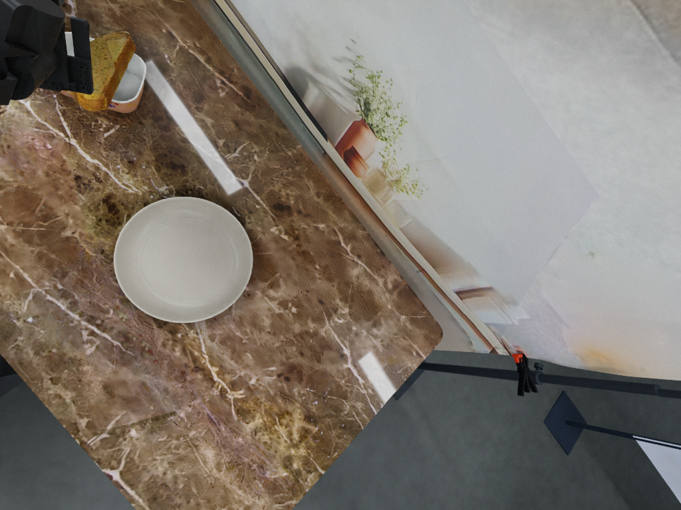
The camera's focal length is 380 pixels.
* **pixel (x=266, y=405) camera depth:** 77.3 centimetres
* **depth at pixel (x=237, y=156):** 86.1 centimetres
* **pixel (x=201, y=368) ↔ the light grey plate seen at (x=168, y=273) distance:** 19.7 centimetres
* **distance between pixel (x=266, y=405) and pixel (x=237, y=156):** 54.3 centimetres
